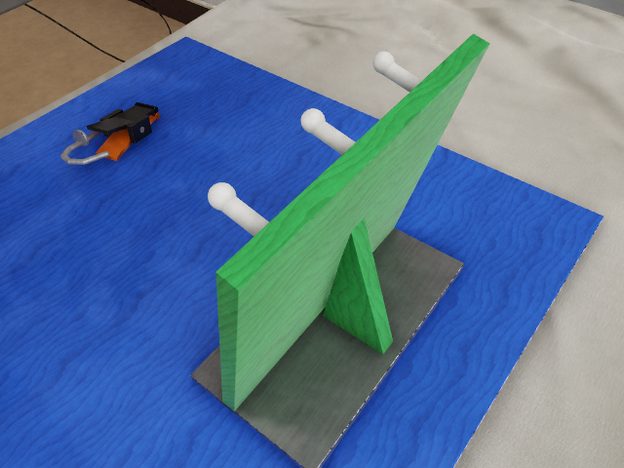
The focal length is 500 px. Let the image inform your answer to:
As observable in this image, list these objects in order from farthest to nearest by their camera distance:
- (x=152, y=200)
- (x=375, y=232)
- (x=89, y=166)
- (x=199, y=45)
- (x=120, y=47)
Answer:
(x=120, y=47) > (x=199, y=45) > (x=89, y=166) > (x=152, y=200) > (x=375, y=232)

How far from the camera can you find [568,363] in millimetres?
338

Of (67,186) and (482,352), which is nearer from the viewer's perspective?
(482,352)

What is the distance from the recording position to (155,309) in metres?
0.37

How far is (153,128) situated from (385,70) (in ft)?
1.07

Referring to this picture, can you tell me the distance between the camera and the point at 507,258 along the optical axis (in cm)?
37.7

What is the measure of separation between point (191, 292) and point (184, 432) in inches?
4.05

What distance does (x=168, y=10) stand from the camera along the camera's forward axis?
5.149 ft

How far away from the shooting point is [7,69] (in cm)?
144.4

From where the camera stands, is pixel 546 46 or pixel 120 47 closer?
pixel 546 46

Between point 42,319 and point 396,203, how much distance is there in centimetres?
26.6

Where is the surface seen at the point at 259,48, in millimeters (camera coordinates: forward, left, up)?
(646, 66, 237)

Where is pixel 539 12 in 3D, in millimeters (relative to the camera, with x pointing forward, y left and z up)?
(639, -293, 285)

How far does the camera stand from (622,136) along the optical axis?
0.46 metres

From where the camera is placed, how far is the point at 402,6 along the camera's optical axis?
2.161 feet

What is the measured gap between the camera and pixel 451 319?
0.35 metres

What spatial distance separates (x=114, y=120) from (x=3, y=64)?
4.098 ft
